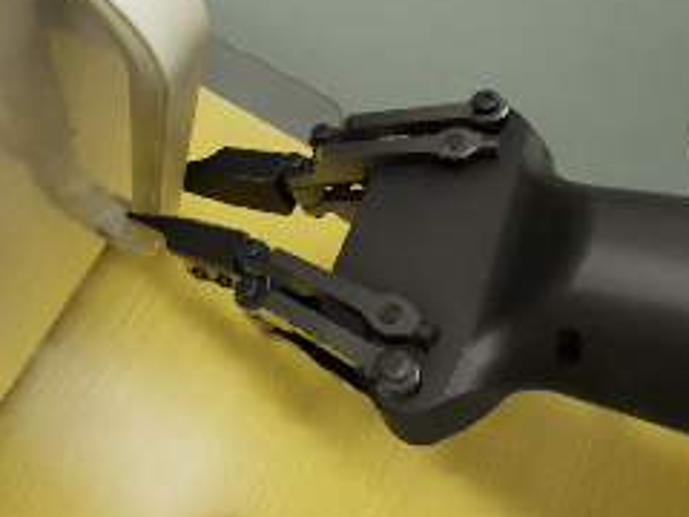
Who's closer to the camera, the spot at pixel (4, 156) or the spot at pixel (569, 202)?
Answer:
spot at pixel (4, 156)
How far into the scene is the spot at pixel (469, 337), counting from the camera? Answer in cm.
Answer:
14.3
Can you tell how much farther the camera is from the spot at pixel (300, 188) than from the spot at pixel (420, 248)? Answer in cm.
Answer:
2.6
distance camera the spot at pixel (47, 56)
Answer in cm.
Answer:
11.3
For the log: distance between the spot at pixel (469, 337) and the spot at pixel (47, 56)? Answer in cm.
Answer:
11.9
